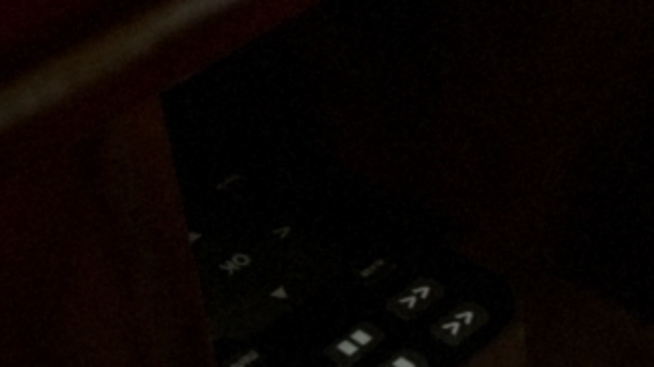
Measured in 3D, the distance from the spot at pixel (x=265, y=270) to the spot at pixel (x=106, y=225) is 12.6 centimeters.
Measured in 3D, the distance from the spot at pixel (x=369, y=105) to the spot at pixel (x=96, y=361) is 16.5 centimeters.
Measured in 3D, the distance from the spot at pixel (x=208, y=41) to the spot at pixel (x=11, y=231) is 3.2 centimeters.
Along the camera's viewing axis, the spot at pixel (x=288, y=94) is 28.2 centimeters out.
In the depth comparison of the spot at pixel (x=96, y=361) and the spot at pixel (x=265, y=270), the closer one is the spot at pixel (x=96, y=361).
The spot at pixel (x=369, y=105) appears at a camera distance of 26.1 centimeters.
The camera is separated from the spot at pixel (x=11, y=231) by 10.2 centimeters.
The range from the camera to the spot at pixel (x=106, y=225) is 8.5 centimeters.
